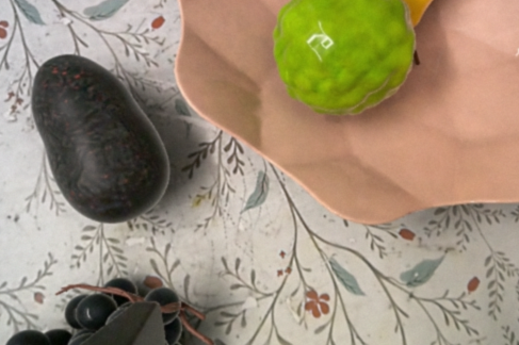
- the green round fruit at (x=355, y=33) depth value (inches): 8.7
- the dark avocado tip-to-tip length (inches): 3.6
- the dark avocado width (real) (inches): 2.0
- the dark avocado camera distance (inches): 8.6
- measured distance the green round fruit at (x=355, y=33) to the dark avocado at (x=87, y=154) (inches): 5.4
